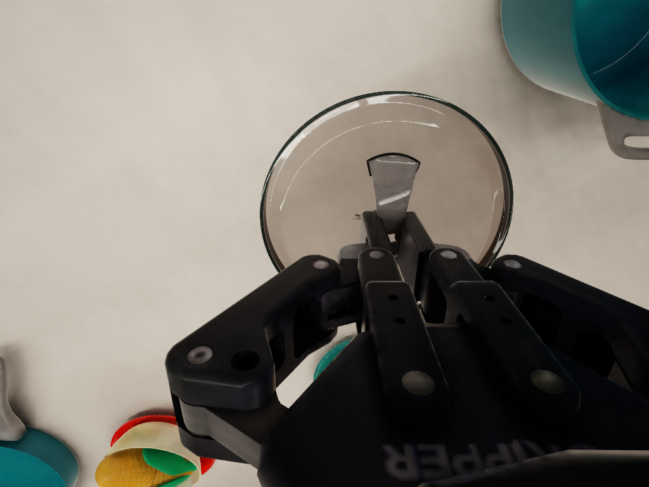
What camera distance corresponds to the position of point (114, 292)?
30.5 centimetres

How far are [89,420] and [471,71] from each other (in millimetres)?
424

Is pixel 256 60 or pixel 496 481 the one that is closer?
pixel 496 481

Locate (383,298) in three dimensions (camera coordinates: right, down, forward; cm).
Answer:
(1.5, 1.4, 9.9)

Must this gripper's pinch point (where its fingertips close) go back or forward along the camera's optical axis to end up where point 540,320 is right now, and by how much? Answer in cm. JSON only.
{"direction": "back", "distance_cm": 4.8}

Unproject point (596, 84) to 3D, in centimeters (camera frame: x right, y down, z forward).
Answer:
(16.5, -9.6, 24.3)

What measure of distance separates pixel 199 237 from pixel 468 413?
0.798 feet

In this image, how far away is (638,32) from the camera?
0.774 feet

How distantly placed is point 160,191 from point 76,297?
116mm

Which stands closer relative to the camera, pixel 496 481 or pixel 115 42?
pixel 496 481

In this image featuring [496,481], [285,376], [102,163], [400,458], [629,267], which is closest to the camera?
[496,481]

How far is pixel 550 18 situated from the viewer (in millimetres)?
175

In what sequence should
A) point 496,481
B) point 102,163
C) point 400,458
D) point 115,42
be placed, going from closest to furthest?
point 496,481, point 400,458, point 115,42, point 102,163

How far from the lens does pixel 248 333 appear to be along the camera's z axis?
0.093m

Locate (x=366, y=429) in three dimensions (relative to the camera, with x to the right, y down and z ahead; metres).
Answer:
(0.008, 0.034, 0.074)

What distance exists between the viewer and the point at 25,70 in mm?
232

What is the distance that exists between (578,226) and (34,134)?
1.232 ft

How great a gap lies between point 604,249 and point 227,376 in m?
0.327

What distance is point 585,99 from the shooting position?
0.640 ft

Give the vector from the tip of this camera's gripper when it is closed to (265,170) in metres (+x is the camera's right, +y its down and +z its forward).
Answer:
(-0.066, -0.044, 0.093)

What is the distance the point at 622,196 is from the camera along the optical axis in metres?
0.288

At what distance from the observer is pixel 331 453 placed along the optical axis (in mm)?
69

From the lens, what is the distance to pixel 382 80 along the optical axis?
24.4cm

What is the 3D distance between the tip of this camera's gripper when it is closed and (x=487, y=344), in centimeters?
9.0

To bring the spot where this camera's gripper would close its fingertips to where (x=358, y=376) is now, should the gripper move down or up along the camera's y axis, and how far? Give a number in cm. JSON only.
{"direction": "down", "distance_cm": 3.3}

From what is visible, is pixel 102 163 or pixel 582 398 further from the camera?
pixel 102 163

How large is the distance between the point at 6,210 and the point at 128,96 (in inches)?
4.76
